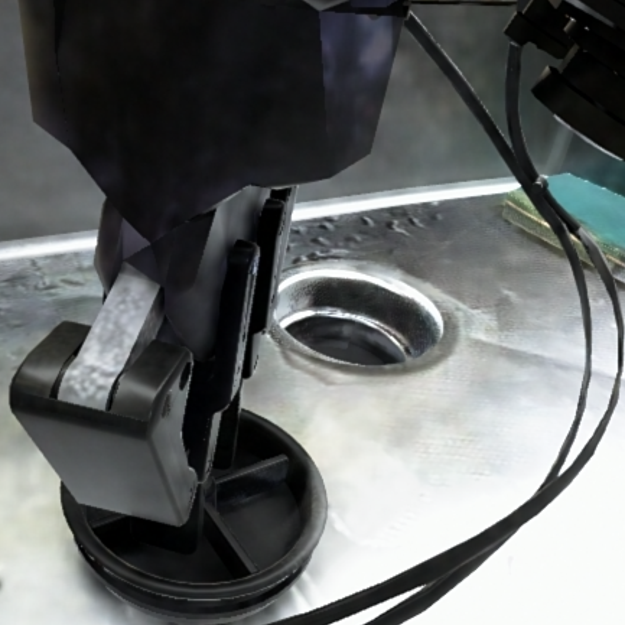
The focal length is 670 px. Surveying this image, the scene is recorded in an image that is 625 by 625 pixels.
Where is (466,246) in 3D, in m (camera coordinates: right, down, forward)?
(0.106, -0.045, 0.469)

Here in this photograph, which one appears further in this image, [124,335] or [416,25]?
[416,25]

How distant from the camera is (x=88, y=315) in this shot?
0.347m

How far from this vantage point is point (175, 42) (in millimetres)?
111

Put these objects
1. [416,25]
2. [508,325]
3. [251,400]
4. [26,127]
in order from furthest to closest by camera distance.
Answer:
[508,325]
[26,127]
[251,400]
[416,25]

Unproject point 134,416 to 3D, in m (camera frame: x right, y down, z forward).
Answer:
(-0.031, 0.018, 0.114)

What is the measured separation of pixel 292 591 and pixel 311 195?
29.9cm

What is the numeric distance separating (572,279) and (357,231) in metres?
0.143

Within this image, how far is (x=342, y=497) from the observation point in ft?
0.862

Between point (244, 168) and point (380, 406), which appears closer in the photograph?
point (244, 168)

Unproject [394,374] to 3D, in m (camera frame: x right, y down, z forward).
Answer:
(0.041, 0.032, 0.340)

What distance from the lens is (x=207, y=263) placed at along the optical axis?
0.447ft

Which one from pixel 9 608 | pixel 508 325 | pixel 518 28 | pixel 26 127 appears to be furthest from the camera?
pixel 508 325

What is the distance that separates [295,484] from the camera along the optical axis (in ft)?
0.783

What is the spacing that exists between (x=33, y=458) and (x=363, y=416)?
142 millimetres

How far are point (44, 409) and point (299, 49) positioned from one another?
0.248ft

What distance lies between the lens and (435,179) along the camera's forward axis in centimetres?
51.9

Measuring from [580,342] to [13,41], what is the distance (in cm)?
33.6

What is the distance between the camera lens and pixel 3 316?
1.095ft

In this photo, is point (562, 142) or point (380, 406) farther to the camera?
point (562, 142)

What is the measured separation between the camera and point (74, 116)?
124mm

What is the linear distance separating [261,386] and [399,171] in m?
0.241

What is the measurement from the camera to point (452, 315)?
0.395 metres
